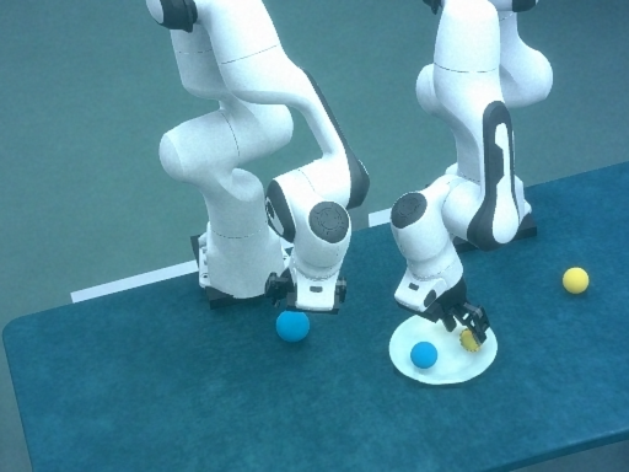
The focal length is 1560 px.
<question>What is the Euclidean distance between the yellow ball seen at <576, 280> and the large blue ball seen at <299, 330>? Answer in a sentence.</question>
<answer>The distance is about 1.8 feet.</answer>
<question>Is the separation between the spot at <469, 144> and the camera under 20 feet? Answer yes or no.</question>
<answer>Yes</answer>
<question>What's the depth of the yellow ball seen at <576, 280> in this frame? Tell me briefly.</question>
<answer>Looks like 9.7 feet.</answer>
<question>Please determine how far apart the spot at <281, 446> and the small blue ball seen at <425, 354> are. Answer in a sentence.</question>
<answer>I'd say 1.0 feet.</answer>
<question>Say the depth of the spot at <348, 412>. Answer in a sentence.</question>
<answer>I'd estimate 9.2 feet.</answer>
